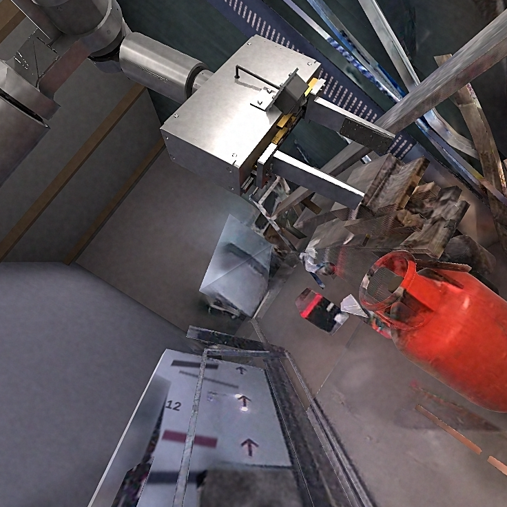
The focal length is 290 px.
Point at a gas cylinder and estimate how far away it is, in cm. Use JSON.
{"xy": [456, 330], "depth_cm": 74.7}
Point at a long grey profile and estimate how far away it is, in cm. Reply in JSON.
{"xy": [367, 1], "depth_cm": 92.9}
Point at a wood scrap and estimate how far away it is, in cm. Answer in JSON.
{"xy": [425, 189], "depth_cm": 80.0}
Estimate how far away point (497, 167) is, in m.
1.031
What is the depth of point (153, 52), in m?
0.293
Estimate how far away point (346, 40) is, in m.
1.103
